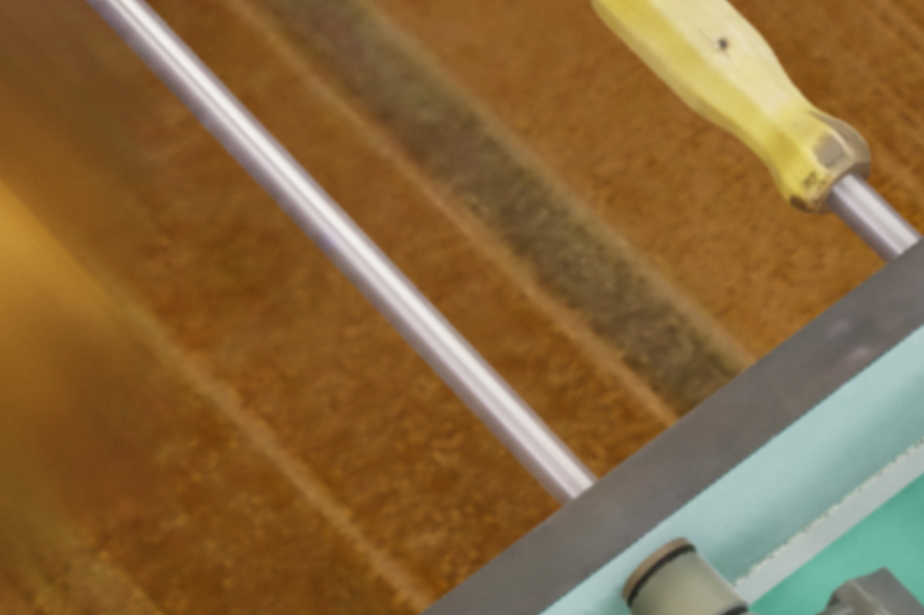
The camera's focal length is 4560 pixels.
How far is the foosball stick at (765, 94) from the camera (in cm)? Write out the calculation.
True size ≈ 3.0 cm
Edges: (727, 132), (786, 74)
Apparent size = √((786 - 727)² + (132 - 74)²) = 83 px
Depth = focal length · true size / apparent size = 4560 · 3.0 / 83 = 164.8 cm
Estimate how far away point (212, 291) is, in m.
2.591
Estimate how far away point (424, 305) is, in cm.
162.3
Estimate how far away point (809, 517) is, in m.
1.629
